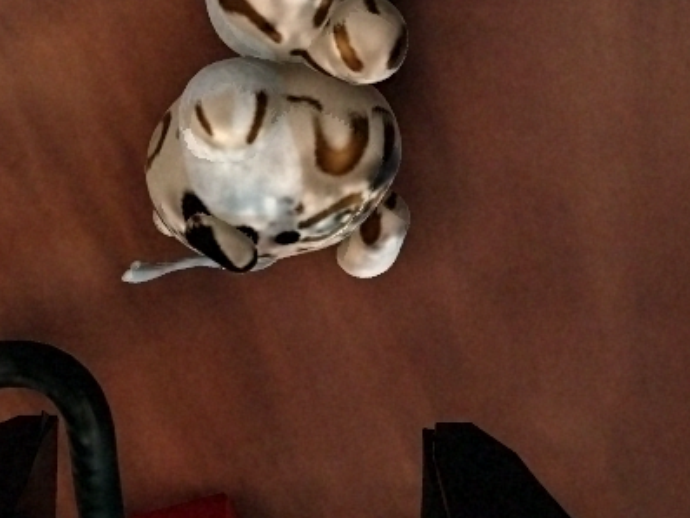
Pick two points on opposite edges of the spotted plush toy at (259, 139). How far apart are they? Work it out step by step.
Actual size ≈ 4.2 cm
Edge pixels: (151, 139), (401, 139)
Size in pixels = 401 − 151 = 250 px
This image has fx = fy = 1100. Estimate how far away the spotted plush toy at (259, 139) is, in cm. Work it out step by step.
Depth = focal length × actual size ÷ size in pixels = 1100 × 4.2 ÷ 250 = 18.5 cm
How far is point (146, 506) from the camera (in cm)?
24.2
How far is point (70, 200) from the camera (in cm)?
21.0
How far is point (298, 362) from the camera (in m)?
0.23
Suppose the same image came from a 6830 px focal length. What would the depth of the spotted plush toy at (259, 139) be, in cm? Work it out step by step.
Depth = focal length × actual size ÷ size in pixels = 6830 × 4.2 ÷ 250 = 114.7 cm
